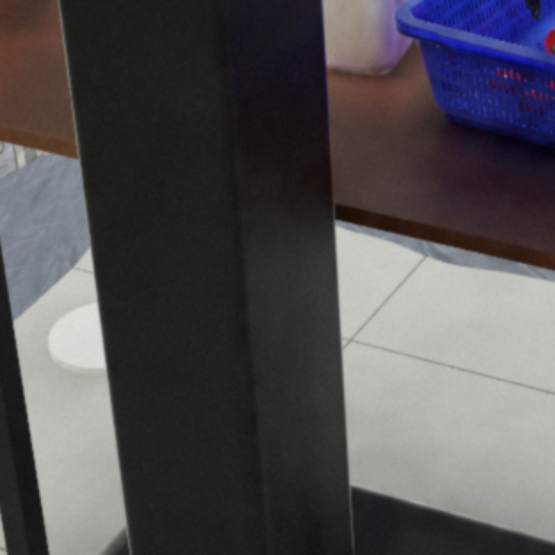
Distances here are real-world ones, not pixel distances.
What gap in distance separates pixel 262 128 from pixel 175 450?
0.322 m

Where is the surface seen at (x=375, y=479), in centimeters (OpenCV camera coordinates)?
(13.0, 26.9, 266.7)

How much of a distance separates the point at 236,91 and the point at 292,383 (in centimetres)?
31.6

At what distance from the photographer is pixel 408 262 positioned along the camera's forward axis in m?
3.116

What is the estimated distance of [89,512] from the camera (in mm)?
2652

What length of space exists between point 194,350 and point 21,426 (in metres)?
0.689

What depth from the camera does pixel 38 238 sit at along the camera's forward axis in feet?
8.474

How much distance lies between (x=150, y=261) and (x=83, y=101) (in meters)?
0.148

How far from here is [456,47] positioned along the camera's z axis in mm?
1838

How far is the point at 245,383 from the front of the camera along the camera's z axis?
1.686 m

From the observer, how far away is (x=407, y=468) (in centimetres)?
268.3

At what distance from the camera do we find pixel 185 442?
1.750 m

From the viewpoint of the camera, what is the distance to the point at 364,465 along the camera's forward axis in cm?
269.5

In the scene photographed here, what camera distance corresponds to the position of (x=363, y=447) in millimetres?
2727

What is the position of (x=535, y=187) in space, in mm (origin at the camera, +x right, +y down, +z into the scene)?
(236, -83, 1826)

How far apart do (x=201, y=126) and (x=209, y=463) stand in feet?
1.112

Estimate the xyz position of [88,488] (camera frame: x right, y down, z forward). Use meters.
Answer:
(-0.252, 0.281, 2.694)
